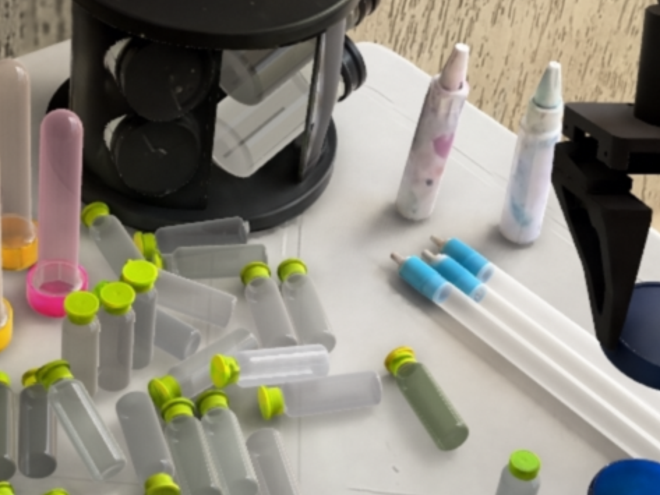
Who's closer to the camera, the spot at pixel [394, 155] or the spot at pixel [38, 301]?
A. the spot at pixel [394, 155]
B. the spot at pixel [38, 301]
B. the spot at pixel [38, 301]
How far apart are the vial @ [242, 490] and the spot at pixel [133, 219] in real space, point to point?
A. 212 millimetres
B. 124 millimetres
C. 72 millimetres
A. 212 millimetres
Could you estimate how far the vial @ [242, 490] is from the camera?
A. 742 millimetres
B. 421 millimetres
A. 742 millimetres
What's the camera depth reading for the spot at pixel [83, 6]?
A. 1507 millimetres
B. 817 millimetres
B. 817 millimetres
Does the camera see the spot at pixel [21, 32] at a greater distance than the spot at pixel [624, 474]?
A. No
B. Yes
B. Yes
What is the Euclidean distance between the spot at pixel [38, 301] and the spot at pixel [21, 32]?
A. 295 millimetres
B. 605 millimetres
A. 295 millimetres
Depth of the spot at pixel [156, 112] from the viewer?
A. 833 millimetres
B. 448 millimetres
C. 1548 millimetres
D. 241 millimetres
A. 833 millimetres
